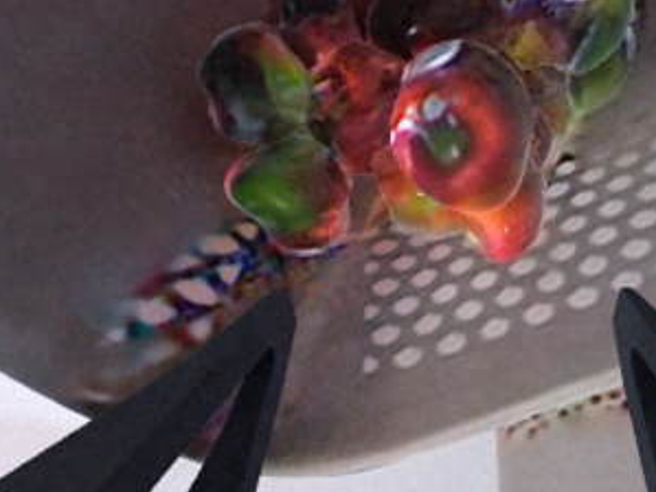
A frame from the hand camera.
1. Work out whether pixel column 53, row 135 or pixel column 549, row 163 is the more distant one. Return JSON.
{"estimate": "pixel column 549, row 163"}
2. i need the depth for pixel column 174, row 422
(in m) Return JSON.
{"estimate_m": 0.097}
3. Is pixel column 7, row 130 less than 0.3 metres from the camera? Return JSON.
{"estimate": true}
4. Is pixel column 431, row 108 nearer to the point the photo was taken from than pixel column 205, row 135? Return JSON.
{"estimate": true}
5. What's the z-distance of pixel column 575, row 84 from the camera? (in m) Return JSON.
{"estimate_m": 0.296}
